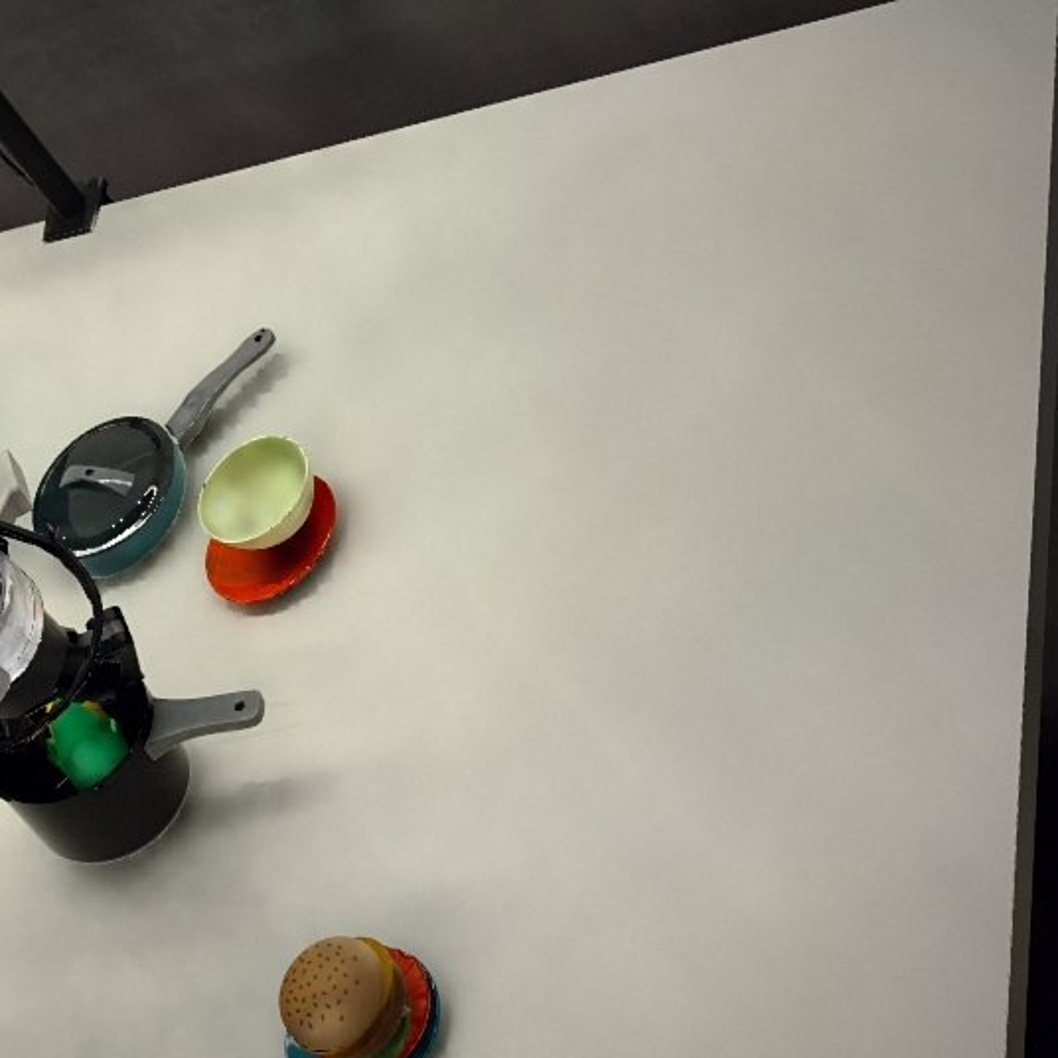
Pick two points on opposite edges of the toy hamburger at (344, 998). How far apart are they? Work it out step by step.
Real size ≈ 8.2 cm
Endpoints: (288, 967), (418, 1039)
Apparent size = √((418 - 288)² + (1039 - 967)²) = 149 px
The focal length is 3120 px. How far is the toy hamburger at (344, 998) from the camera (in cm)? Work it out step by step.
Depth = focal length · real size / apparent size = 3120 · 8.2 / 149 = 171.7 cm
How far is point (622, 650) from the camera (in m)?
1.82
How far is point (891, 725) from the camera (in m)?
1.69
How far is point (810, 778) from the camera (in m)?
1.70
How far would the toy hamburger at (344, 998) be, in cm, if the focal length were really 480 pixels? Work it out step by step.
Depth = focal length · real size / apparent size = 480 · 8.2 / 149 = 26.4 cm
